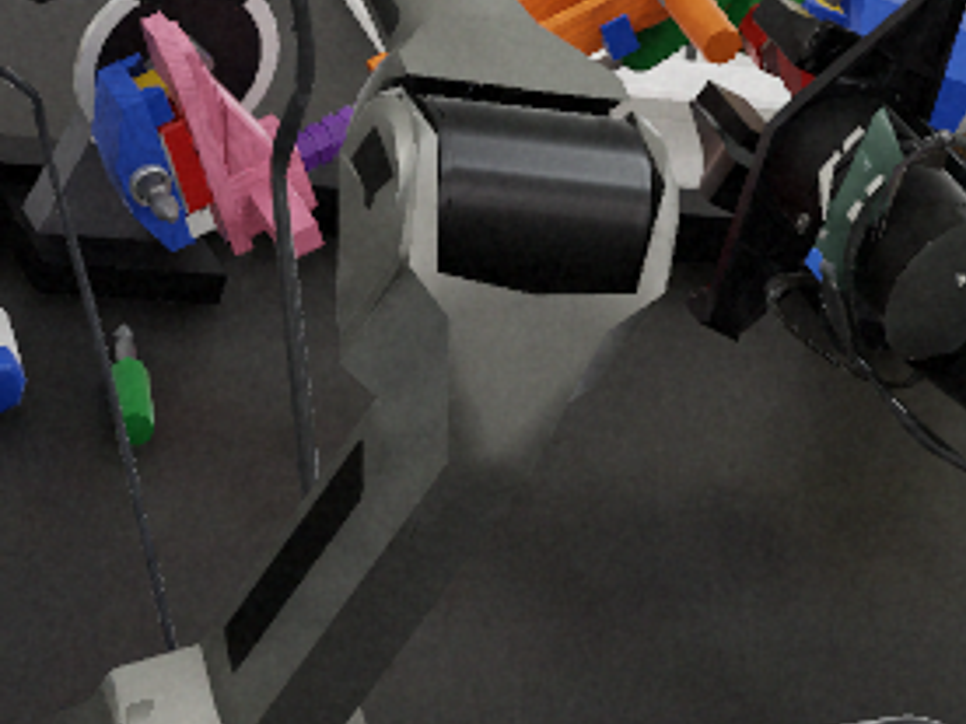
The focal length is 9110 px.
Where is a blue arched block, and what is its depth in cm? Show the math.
Position in the image: (117, 96)
Edge pixels: (112, 63), (178, 247)
Size in the image = √((178 − 112)² + (247 − 63)²) = 195 px
Physical size ≈ 7.9 cm
Distance from the camera = focal length × physical size / size in the image = 9110 × 7.9 / 195 = 369.1 cm
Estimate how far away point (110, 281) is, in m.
3.62
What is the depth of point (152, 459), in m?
3.51
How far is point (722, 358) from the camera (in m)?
3.75
